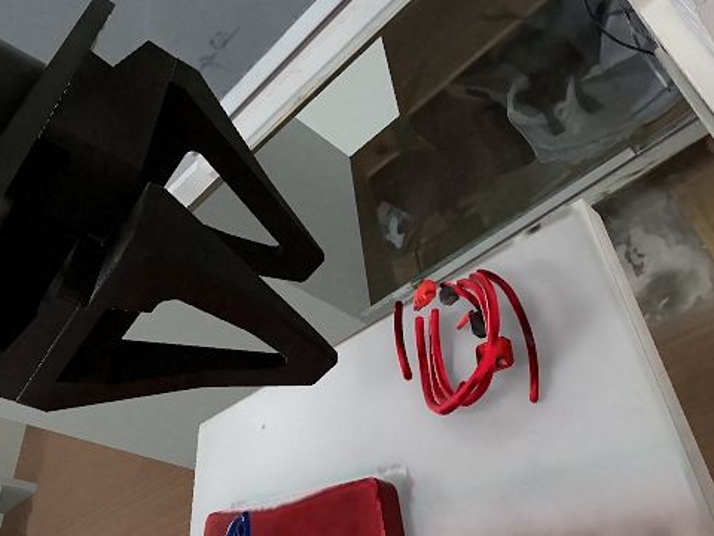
Check: the spot at (506, 289) nearer than 400 mm to camera?
yep
Tell me the distance between the camera and the red coil located at (479, 323). Give it in mm.
267 mm
Between the spot at (278, 517) and the spot at (130, 289), what's closest to the camera?
the spot at (130, 289)
Camera-to-spot at (127, 392) range in mm?
166 mm
